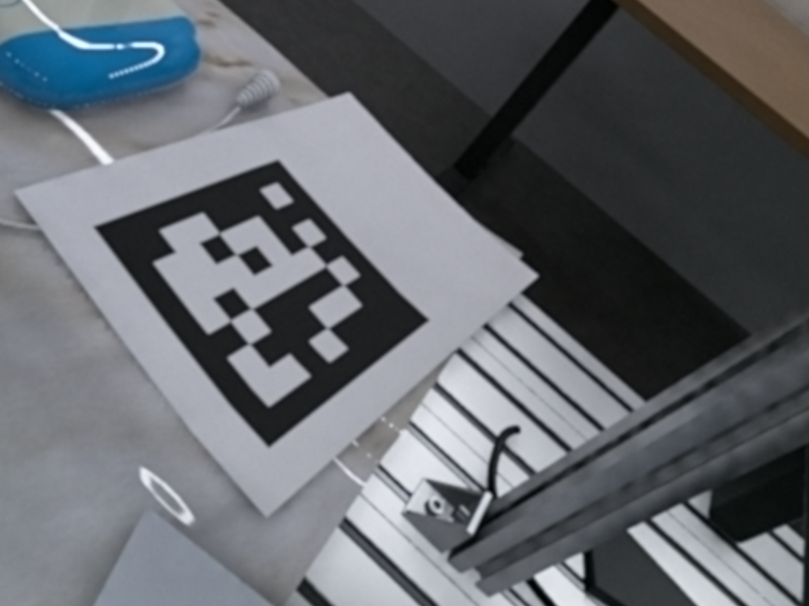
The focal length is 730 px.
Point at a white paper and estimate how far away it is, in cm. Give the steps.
Pixel: (227, 252)
Edge pixels: (176, 143), (401, 396)
Apparent size = sqrt((401 - 176)^2 + (396 - 143)^2) = 339 px
Physical size: about 21.8 cm
Distance from the camera = focal length * physical size / apparent size = 730 * 21.8 / 339 = 46.9 cm
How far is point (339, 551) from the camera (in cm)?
36.3
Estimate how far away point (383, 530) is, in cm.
38.1
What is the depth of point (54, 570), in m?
0.30
